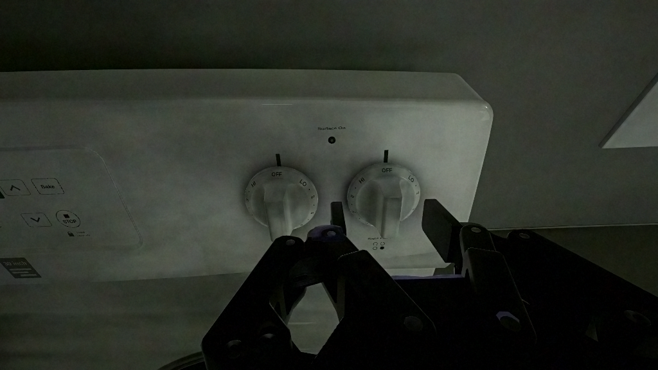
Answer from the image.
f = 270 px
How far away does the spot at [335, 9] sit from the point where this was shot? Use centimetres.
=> ~20.9cm
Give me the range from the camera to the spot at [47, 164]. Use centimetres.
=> ~18.5cm
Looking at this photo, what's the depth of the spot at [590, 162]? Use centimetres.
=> ~32.6cm
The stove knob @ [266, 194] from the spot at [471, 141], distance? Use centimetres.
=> ~14.0cm
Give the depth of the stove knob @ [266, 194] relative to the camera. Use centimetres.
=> ~16.8cm
